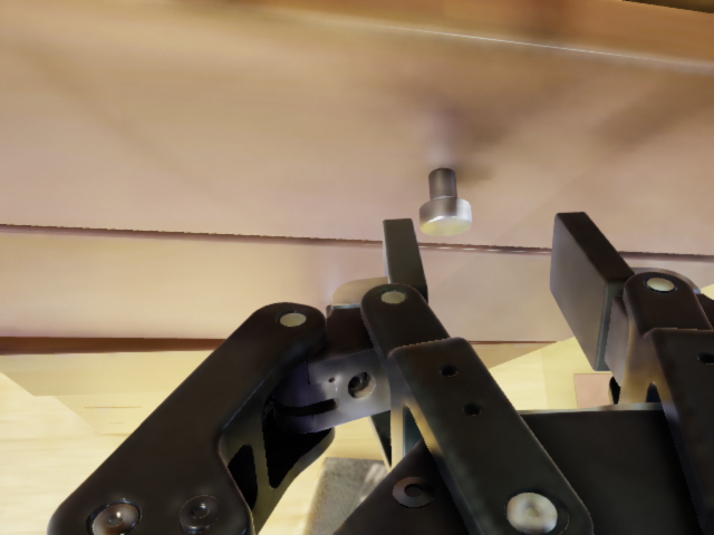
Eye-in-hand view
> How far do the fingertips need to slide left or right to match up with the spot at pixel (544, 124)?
1.6 centimetres to the right.
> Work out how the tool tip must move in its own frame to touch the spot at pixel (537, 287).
5.5 centimetres to the right, then 7.8 centimetres down, then 12.8 centimetres forward.
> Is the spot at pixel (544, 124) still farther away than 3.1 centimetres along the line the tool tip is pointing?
No.
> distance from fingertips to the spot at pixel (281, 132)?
5.7 centimetres.
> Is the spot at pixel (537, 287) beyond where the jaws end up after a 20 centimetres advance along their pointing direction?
No.
